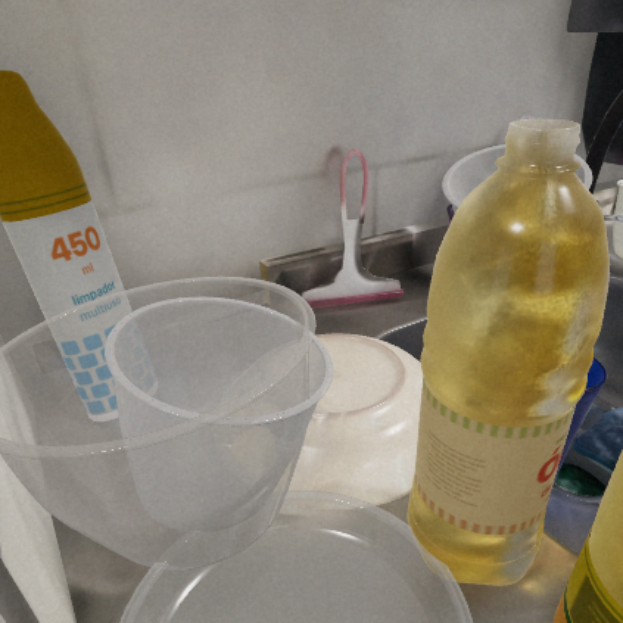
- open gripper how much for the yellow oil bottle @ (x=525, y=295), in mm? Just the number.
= 71
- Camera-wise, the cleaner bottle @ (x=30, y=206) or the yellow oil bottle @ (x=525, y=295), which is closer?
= yellow oil bottle
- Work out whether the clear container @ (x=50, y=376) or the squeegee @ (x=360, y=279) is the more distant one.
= squeegee
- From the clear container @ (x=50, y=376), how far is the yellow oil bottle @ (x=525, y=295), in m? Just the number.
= 0.298
